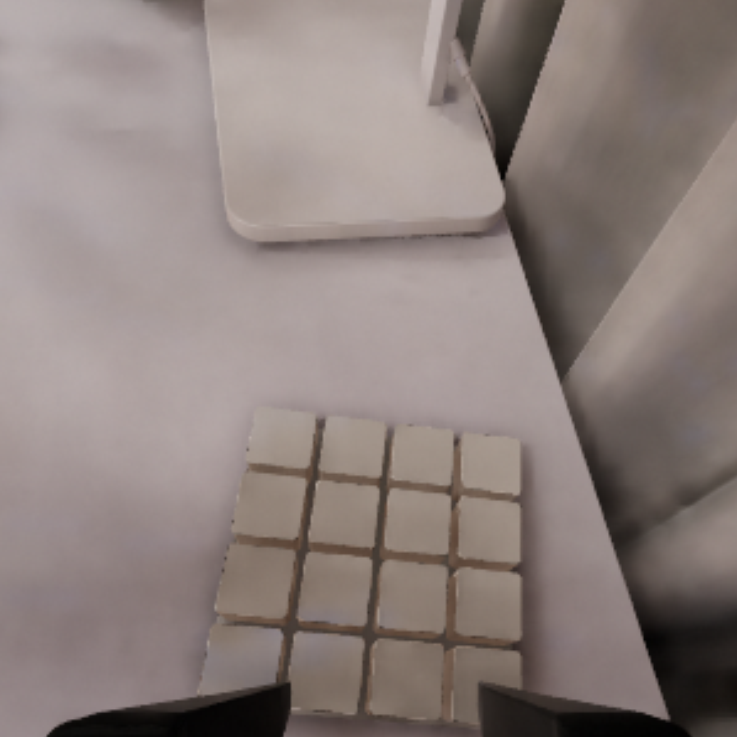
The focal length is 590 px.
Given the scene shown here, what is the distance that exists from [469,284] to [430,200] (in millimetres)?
53

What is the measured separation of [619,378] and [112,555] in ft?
0.919

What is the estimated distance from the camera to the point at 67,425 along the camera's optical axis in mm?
287

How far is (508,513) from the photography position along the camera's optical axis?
9.95 inches

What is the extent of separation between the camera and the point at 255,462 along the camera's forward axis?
0.258 meters

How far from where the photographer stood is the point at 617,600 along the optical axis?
25.9cm

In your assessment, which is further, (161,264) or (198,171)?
(198,171)

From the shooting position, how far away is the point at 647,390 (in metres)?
0.334

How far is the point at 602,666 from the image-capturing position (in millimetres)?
242

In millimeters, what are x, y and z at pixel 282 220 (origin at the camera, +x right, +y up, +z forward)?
(-45, 77, 338)

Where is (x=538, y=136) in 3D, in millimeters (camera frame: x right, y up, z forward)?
(115, 150, 410)

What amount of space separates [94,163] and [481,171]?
226 millimetres

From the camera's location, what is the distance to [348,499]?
0.252 metres

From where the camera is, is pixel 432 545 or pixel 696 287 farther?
pixel 696 287

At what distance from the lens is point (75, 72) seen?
1.350 ft

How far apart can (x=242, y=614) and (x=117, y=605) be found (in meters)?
0.061

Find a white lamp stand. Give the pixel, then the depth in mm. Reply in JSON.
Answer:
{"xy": [375, 82], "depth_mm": 404}

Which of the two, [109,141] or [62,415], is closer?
[62,415]
